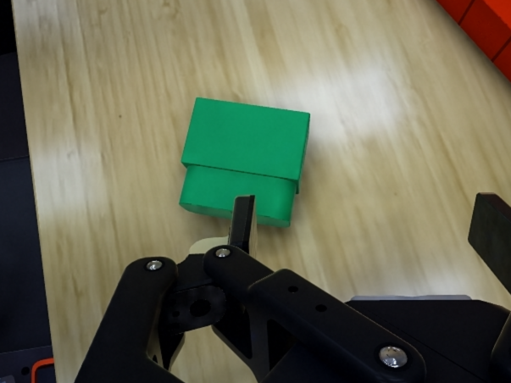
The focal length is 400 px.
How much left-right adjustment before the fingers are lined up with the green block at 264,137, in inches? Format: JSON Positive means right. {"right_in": -1.7}
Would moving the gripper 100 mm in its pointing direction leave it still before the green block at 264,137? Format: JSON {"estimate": false}
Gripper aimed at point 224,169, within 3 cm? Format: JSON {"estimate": false}
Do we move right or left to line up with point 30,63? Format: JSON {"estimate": "left"}
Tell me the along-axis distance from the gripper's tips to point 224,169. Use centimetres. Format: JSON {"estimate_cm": 3.9}
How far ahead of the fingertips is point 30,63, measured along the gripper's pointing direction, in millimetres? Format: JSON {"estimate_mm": 119}
